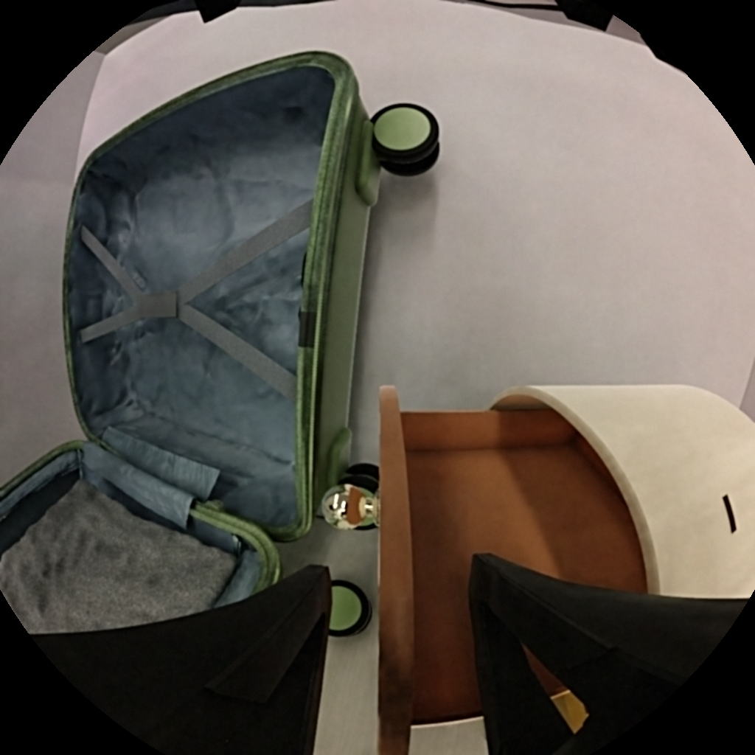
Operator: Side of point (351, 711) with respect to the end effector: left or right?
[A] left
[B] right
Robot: A
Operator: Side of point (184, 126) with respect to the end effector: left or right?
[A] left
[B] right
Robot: A
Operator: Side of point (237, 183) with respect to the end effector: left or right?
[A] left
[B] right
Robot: A
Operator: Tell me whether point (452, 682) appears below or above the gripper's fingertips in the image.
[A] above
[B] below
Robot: B
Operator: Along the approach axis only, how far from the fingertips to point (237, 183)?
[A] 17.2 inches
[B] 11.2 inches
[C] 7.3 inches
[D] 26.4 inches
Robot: C
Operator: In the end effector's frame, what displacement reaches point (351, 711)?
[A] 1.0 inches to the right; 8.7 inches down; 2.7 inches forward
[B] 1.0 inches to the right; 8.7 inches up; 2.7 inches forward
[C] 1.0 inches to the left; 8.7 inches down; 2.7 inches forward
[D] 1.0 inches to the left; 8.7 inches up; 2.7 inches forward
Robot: C
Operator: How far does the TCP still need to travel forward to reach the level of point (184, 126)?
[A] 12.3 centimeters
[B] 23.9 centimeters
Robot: A
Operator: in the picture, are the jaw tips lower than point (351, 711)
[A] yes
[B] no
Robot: B
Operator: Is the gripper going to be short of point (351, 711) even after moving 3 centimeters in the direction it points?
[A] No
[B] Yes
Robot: B
